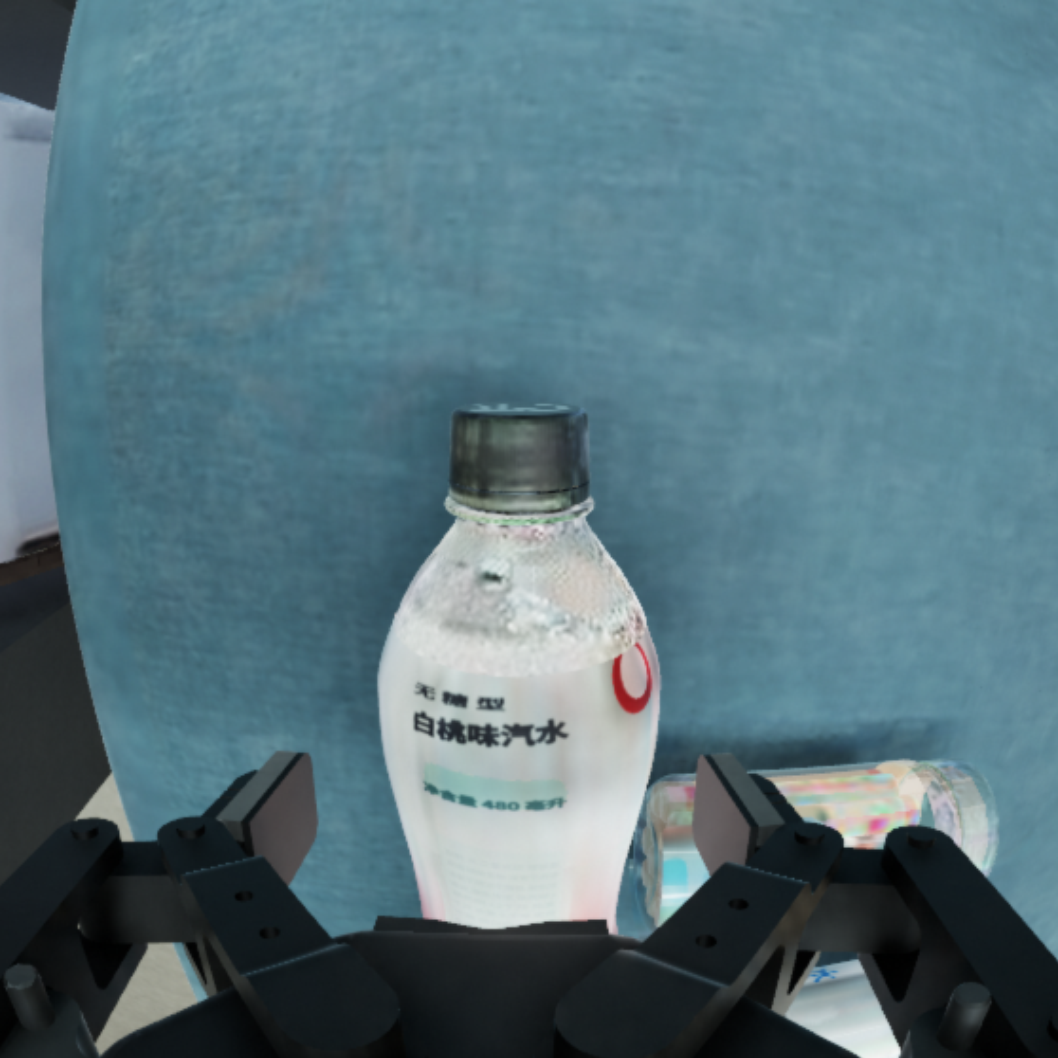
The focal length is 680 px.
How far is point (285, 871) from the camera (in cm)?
11.9
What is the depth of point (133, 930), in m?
0.089
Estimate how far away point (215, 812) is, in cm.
11.4
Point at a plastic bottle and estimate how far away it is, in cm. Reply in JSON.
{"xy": [484, 787], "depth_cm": 13.3}
